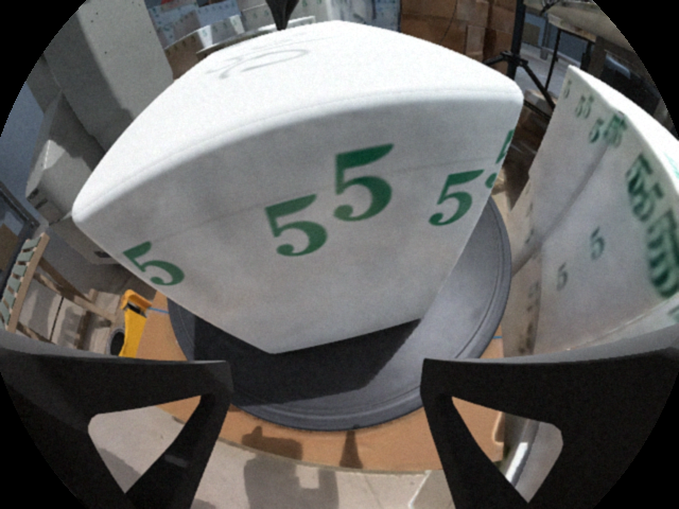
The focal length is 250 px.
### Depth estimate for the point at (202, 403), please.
Roughly 6.1 centimetres.

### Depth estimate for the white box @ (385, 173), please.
Roughly 5.8 centimetres.

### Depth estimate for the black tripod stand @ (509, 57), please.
Roughly 44.2 centimetres.

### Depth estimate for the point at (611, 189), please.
Roughly 9.4 centimetres.

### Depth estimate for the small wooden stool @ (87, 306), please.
Roughly 35.2 centimetres.

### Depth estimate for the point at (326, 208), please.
Roughly 6.4 centimetres.

